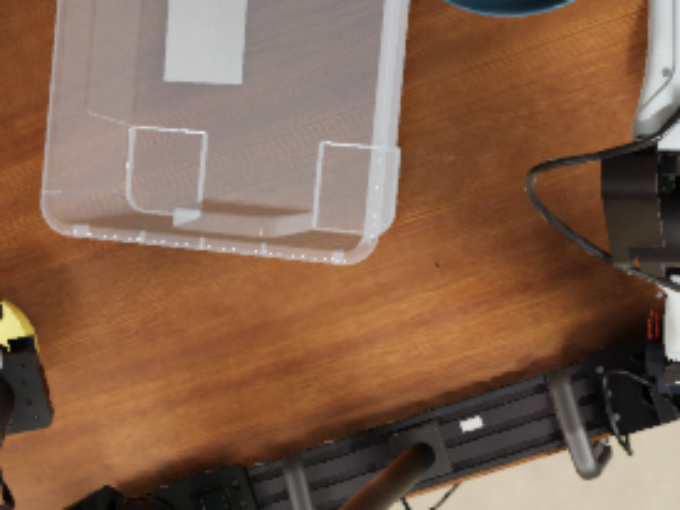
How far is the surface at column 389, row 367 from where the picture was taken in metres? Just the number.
1.35
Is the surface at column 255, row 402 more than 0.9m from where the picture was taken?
yes
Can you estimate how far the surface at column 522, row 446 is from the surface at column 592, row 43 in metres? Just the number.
0.33
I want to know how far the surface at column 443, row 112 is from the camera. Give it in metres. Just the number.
1.33
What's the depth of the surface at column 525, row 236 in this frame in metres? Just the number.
1.31
